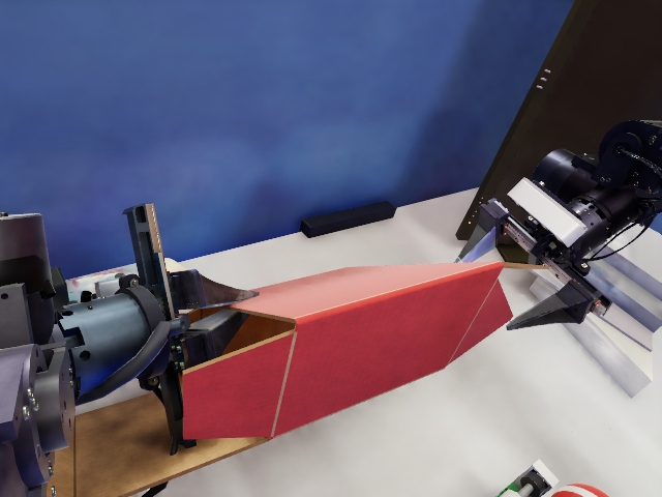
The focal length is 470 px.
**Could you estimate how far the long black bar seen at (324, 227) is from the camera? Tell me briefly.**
From the lens, the long black bar seen at (324, 227) is about 0.738 metres away.

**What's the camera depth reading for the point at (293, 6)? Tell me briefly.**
The estimated depth of the point at (293, 6) from the camera is 0.488 metres.

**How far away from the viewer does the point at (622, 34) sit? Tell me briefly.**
The point at (622, 34) sits 0.586 metres from the camera.

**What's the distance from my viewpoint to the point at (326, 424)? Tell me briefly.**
The point at (326, 424) lies at roughly 0.508 metres from the camera.

